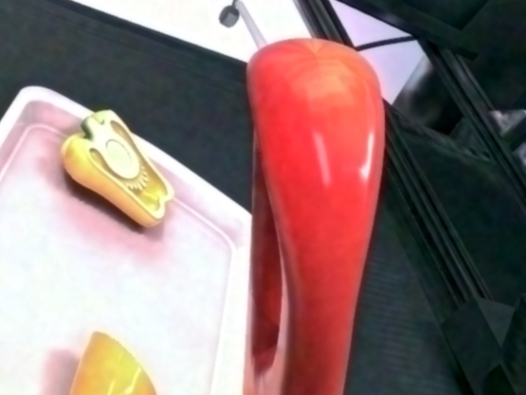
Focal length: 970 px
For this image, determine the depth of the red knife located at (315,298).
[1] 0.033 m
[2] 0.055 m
2

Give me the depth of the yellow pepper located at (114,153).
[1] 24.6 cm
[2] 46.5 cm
2

